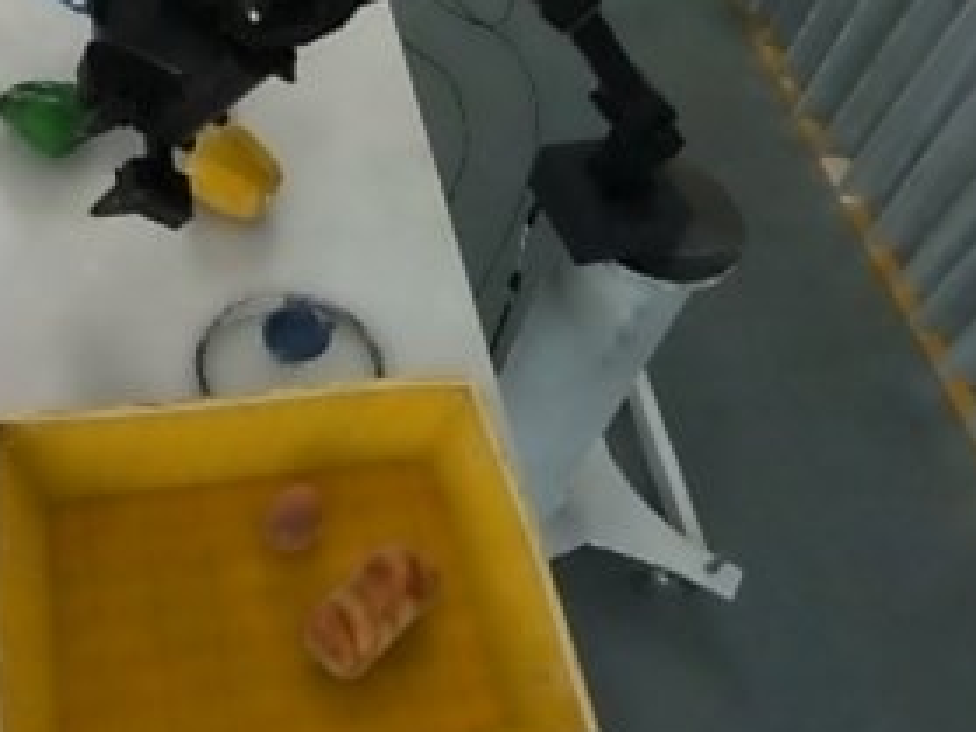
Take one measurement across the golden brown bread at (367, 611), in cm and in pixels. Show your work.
Physical span ≈ 11.7 cm
Opposite edges: (318, 661), (426, 553)
Span in pixels = √((426 − 318)² + (661 − 553)²) = 153 px
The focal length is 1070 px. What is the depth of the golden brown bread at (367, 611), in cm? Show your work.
Distance = focal length × physical span / span in pixels = 1070 × 11.7 / 153 = 81.8 cm
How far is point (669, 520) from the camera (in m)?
1.92
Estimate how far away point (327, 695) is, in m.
0.80
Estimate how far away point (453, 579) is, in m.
0.88
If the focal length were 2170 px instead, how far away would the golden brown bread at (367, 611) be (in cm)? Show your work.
Distance = focal length × physical span / span in pixels = 2170 × 11.7 / 153 = 165.9 cm
